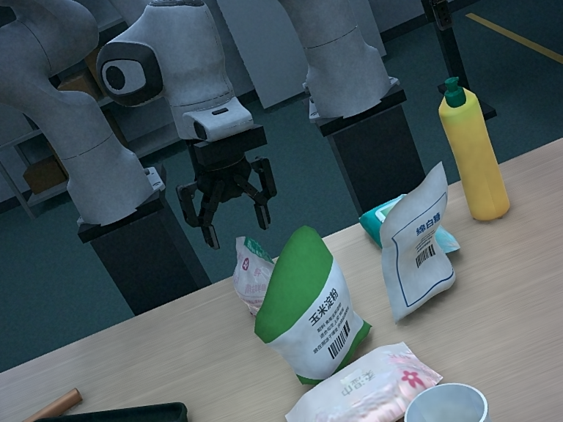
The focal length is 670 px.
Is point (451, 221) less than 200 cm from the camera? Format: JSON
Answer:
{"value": true}
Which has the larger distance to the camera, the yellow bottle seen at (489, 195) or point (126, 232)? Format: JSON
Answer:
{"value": "point (126, 232)"}
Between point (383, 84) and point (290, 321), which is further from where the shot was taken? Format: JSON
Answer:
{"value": "point (383, 84)"}
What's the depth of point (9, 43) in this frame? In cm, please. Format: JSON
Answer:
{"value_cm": 110.8}
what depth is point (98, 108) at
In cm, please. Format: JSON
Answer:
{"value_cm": 122.9}
